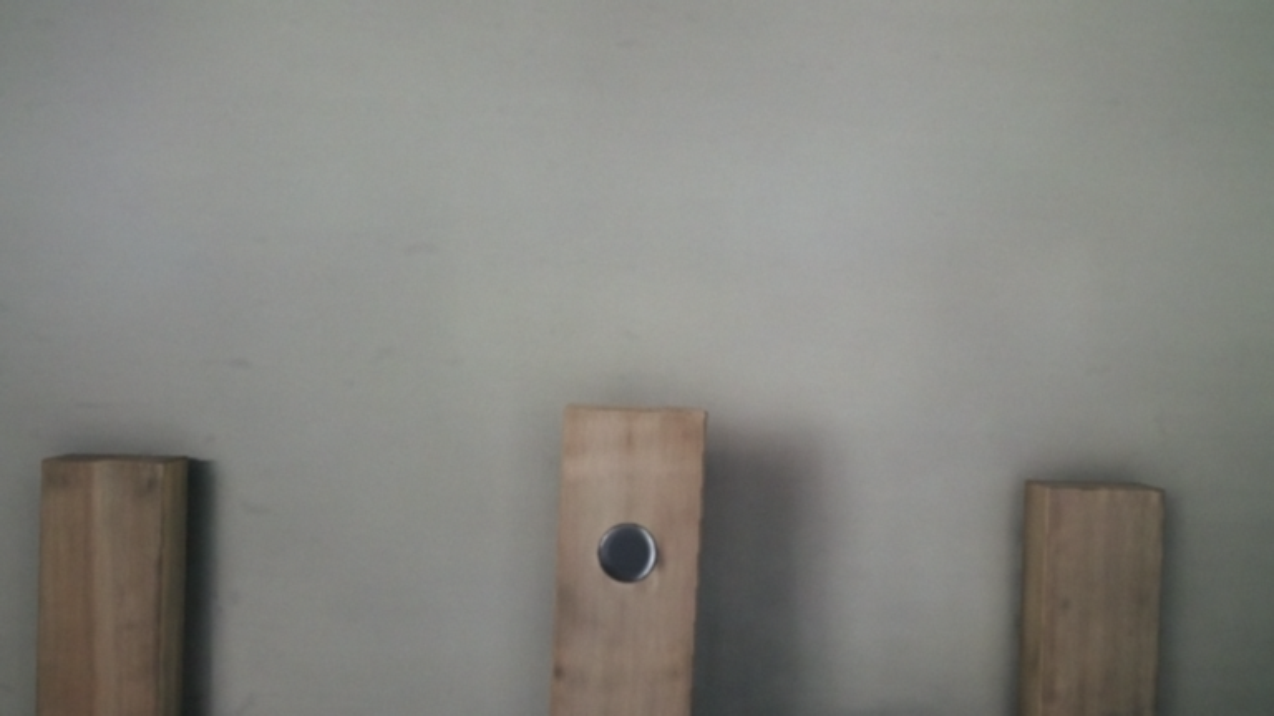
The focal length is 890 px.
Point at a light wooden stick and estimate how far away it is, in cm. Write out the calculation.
Pixel: (632, 529)
Opposite edges: (556, 557), (699, 564)
Apparent size = √((699 - 556)² + (564 - 557)²) = 143 px
True size ≈ 1.7 cm
Distance = focal length × true size / apparent size = 890 × 1.7 / 143 = 10.6 cm
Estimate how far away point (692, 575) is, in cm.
10.6
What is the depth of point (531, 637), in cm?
13.6
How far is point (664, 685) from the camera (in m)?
0.106
